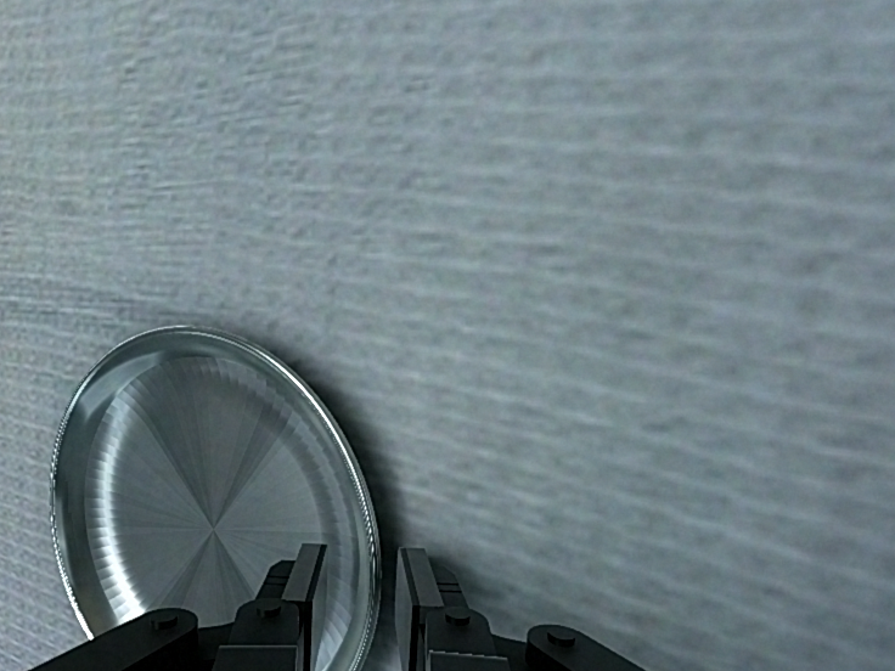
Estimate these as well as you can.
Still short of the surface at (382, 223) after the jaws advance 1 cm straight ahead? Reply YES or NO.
YES
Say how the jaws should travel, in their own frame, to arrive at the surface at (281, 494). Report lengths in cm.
2.6 cm left / 1.6 cm up / 3.6 cm forward
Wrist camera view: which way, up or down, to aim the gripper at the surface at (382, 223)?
up
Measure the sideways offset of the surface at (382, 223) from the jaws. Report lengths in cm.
0.6 cm right
